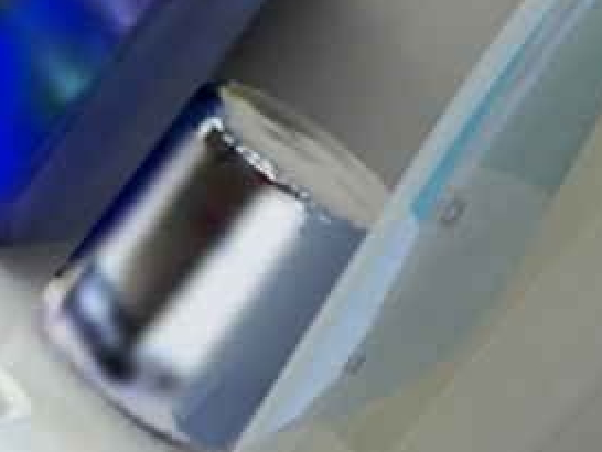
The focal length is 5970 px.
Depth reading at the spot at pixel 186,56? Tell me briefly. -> Along the camera's viewing axis, the spot at pixel 186,56 is 94.0 centimetres out.
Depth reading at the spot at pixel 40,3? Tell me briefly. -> Along the camera's viewing axis, the spot at pixel 40,3 is 91.2 centimetres out.
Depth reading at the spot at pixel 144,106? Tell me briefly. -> Along the camera's viewing axis, the spot at pixel 144,106 is 94.1 centimetres out.
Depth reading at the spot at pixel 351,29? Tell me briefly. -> Along the camera's viewing axis, the spot at pixel 351,29 is 96.0 centimetres out.
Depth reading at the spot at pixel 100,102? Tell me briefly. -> Along the camera's viewing axis, the spot at pixel 100,102 is 91.8 centimetres out.
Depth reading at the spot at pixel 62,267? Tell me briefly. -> Along the camera's viewing axis, the spot at pixel 62,267 is 91.6 centimetres out.
